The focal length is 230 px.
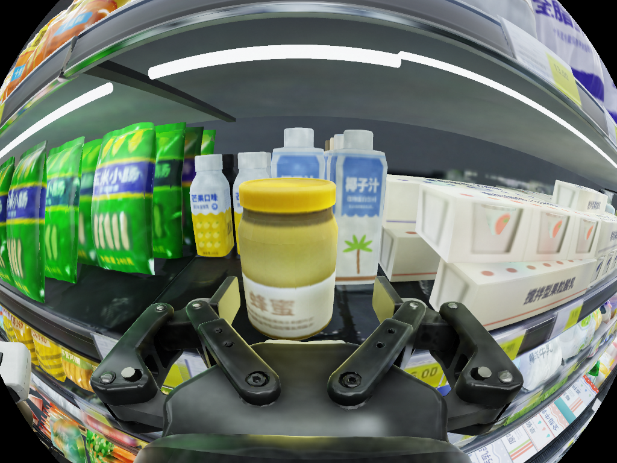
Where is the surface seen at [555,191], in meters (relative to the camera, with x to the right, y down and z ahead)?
(0.383, -0.062, 0.214)

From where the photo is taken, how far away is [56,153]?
0.597 ft

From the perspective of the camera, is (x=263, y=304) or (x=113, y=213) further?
(x=113, y=213)

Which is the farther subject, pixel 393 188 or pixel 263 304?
pixel 393 188

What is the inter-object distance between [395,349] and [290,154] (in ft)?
0.577

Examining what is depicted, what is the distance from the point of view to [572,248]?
14.0 cm

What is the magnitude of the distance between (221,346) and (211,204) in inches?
9.18

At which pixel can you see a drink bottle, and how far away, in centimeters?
(216,225), 27.7 centimeters

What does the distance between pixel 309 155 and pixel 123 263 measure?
0.251 m

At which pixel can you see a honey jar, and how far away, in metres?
(278, 257), 0.131 metres

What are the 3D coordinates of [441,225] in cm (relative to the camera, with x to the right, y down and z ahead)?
(11.0, -0.5, 17.2)

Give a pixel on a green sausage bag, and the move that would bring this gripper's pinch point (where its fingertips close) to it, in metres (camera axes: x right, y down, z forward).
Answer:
[43, 223], offset (-0.300, -0.043, -0.014)

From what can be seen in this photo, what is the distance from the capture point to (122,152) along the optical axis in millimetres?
207

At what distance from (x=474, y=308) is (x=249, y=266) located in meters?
0.163

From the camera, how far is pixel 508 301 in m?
0.136

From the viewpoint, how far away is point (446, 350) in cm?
8.9

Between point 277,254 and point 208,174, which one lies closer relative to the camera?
point 277,254

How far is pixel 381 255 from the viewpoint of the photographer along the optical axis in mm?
268

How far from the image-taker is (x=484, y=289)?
0.427 feet

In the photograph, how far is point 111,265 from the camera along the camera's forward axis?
8.84 inches

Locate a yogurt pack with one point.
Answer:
(538, 282)
